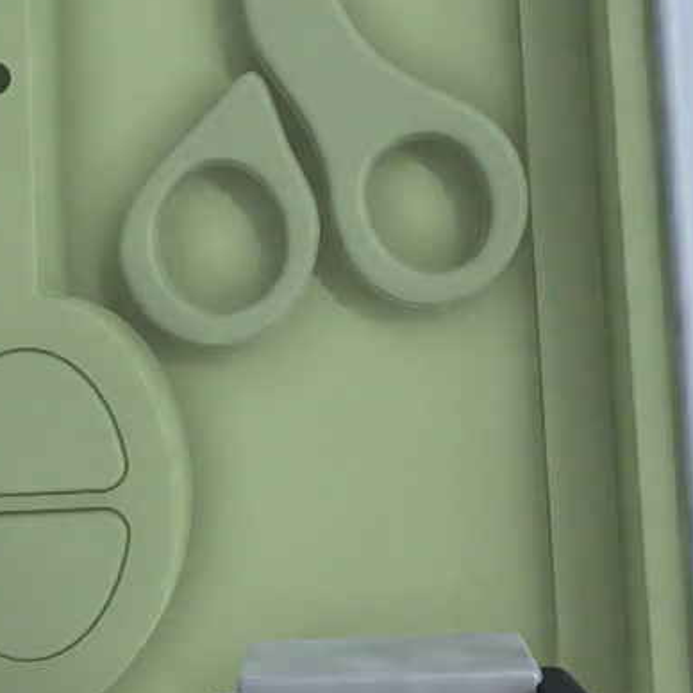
> Does the gap between the lens and the point at <165, 211> exceed 10 cm? Yes or no?
yes
> Of the point at <363, 686> and the point at <272, 333>, which has the smaller depth?
the point at <363, 686>
> Find the depth of the point at <677, 618>. [cm]
about 16.0 cm
> Depth estimate for the point at <643, 63>, please. [cm]
about 16.0 cm
> Estimate the distance from the camera to the point at <91, 493>. [cm]
about 16.0 cm
